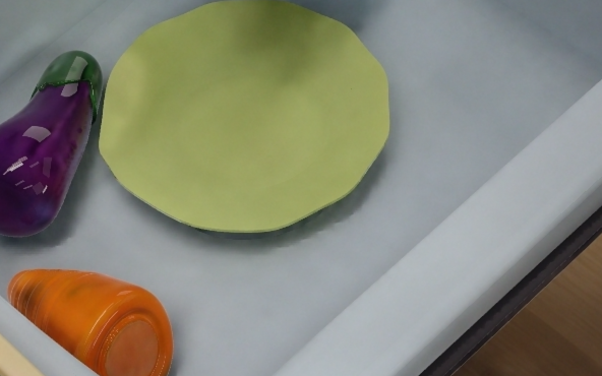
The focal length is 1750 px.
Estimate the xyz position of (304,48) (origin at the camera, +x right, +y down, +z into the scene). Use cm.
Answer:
(0.1, -4.1, 51.5)

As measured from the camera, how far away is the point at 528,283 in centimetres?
42.0

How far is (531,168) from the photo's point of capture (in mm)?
423

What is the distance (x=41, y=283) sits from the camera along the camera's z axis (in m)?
0.450

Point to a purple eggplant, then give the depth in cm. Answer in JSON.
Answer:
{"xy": [15, 201], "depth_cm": 46.6}

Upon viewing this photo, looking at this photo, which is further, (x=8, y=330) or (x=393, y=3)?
(x=393, y=3)

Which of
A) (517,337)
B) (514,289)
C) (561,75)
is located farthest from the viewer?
(517,337)

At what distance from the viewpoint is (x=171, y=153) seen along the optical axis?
497mm

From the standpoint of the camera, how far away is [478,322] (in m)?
0.414

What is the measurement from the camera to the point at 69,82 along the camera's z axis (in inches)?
19.58

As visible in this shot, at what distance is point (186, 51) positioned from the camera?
1.697 ft

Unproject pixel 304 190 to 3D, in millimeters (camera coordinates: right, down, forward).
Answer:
(1, 1, 481)

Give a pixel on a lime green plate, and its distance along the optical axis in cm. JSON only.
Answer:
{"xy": [280, 106], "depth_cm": 50.6}

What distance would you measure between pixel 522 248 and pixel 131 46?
0.155m

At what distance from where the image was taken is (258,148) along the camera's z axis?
0.496m

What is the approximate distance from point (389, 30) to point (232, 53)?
4.8 centimetres

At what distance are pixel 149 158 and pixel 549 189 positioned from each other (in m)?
0.126

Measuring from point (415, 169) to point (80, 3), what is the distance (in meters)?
0.114

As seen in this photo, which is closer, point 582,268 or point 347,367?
point 347,367
